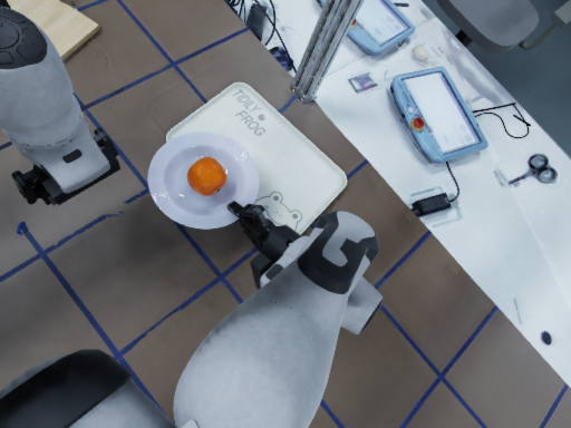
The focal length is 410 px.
(1) I wonder if the orange seen at [204, 184] is further away from the camera than the scissors seen at [543, 167]. Format: JSON
Solution: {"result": false}
(2) Taking depth into account, what's the distance between the orange seen at [204, 184] and the scissors seen at [543, 167], in centimetres? Format: JSON
Solution: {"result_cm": 111.1}
(3) Of the surface at [9, 159] and the card seen at [357, 84], which sits deeper in the scene? Format: JSON
Solution: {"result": "card seen at [357, 84]"}
(4) Tell me how far it is between the card seen at [357, 84] and the small adapter seen at [442, 200]. (in centimetres) Format: JSON
Solution: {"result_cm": 42.8}
(5) How much is the distance from the surface at [9, 159] to the surface at [32, 94], in centimetres? Format: JSON
Solution: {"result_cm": 53.6}
(6) Where along the depth axis is the surface at [355, 50], counting from the camera, in centimetres? Format: JSON
Solution: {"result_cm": 128.9}
(7) Can you estimate how far the surface at [443, 206] is from the surface at [536, 285], in centimetres? Format: JSON
Solution: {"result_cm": 35.0}
